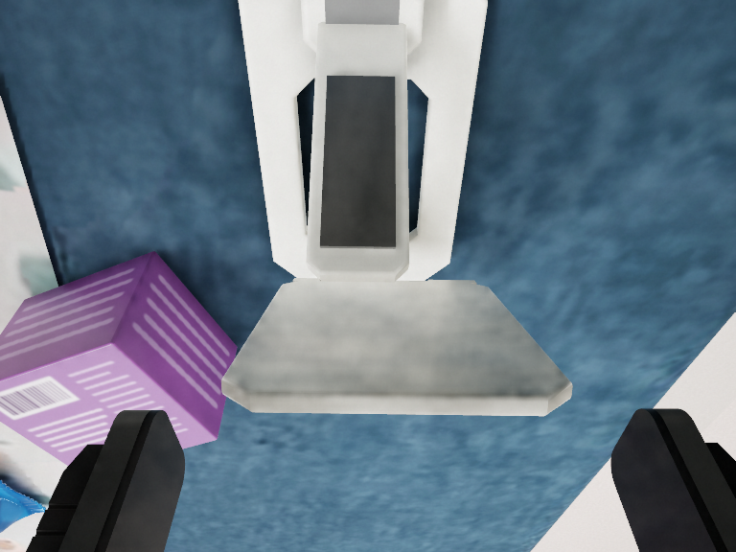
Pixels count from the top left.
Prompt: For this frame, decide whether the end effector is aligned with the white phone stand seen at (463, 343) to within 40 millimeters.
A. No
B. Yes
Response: B

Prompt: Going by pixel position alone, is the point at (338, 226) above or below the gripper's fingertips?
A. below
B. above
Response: B

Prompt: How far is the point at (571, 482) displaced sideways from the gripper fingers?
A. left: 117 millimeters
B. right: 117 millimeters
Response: B

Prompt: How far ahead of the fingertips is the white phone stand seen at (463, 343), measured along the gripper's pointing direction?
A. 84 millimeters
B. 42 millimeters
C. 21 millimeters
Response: C

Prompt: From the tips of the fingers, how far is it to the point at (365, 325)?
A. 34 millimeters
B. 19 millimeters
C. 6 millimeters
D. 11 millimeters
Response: A

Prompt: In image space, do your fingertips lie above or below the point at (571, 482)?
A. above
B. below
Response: A

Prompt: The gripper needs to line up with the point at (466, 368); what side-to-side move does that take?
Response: right: 14 millimeters

